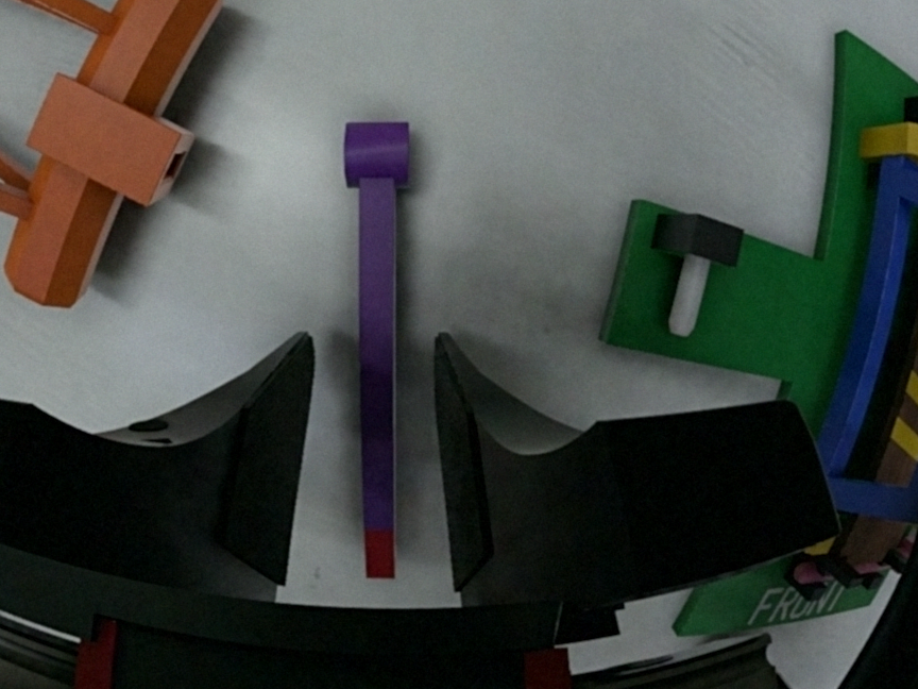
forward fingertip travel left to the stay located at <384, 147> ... 3.5 centimeters
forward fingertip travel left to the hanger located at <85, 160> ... 2.1 centimeters
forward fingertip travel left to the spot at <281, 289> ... 2.1 centimeters
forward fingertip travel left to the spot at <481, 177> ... 4.5 centimeters
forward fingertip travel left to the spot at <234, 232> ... 3.4 centimeters
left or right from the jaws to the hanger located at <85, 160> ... left
